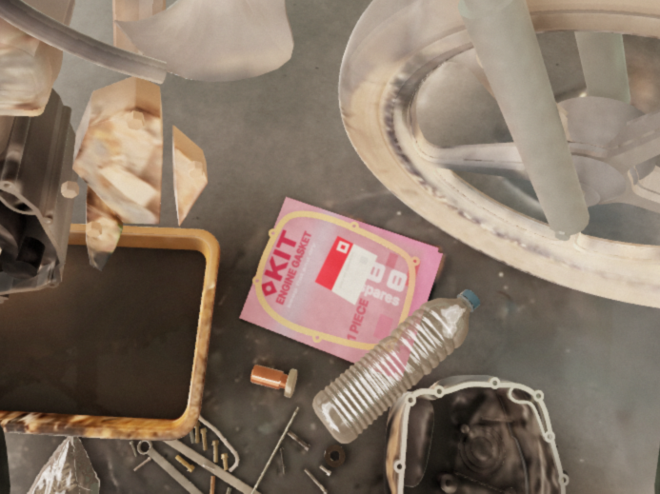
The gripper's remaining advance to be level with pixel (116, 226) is 398 millimetres.
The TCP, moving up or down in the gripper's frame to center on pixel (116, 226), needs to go 36 millimetres down.
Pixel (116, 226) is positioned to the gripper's left.
